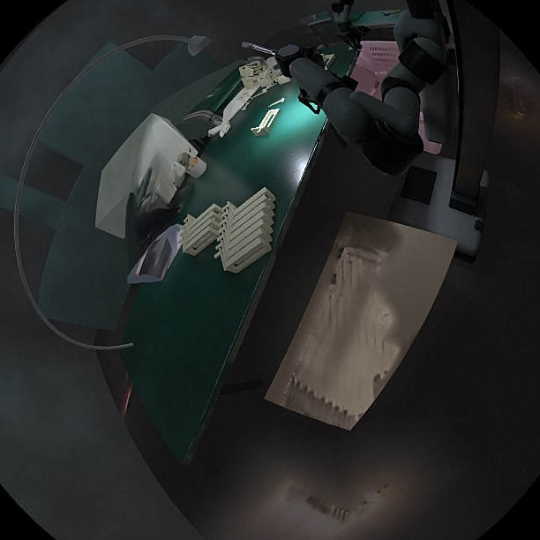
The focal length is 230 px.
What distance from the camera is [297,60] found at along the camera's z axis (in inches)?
12.52

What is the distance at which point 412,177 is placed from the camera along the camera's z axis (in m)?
0.925

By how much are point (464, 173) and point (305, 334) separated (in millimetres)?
846

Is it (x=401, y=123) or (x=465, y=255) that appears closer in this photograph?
(x=401, y=123)

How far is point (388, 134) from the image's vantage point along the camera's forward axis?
0.259m

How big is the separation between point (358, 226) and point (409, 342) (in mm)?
426

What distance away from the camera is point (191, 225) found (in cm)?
74.0

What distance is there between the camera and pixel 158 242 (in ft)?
2.863

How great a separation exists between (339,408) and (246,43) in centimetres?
160.9

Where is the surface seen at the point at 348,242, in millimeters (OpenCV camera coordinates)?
(275, -97, 777)

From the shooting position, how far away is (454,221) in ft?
2.552

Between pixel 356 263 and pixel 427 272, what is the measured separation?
239 mm

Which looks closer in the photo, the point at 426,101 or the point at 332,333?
the point at 426,101

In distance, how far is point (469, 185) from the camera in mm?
626

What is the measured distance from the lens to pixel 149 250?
91.6 cm

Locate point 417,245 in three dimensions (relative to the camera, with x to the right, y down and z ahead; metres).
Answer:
(0.472, -0.079, 0.641)

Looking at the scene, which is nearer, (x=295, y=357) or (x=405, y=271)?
(x=405, y=271)
